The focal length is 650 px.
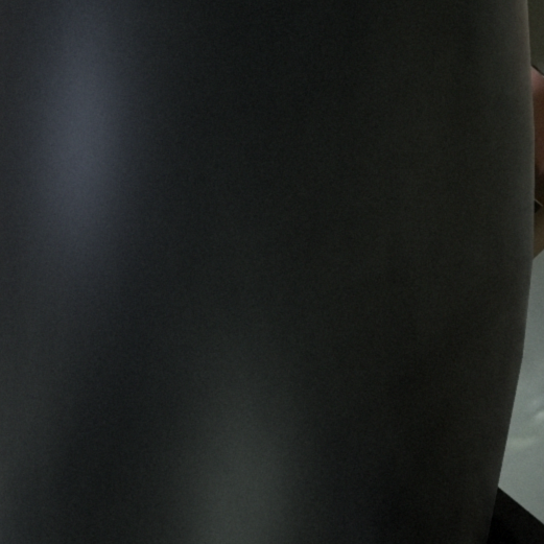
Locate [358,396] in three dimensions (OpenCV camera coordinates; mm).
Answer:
(7, 10, 52)

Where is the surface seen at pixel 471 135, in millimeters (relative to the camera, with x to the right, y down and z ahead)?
(16, -11, 52)

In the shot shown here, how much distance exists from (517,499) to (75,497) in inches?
5.74

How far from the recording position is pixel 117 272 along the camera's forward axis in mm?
49

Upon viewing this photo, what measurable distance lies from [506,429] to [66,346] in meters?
0.047

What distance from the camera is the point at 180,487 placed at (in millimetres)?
53

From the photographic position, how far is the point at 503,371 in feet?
0.208

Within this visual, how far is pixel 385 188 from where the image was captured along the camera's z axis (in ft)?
0.158

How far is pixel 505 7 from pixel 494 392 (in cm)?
3.5

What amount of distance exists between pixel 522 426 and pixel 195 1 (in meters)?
0.147

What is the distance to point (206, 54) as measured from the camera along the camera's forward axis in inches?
1.75

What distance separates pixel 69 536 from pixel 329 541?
24 millimetres

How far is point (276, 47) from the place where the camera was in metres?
0.044

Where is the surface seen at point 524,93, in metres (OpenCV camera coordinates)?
(0.023, -0.016, 0.058)

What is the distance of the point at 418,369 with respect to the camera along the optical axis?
0.177 feet

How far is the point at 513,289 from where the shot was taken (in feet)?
0.199

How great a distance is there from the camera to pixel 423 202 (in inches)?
1.97

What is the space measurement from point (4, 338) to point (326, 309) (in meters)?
0.028
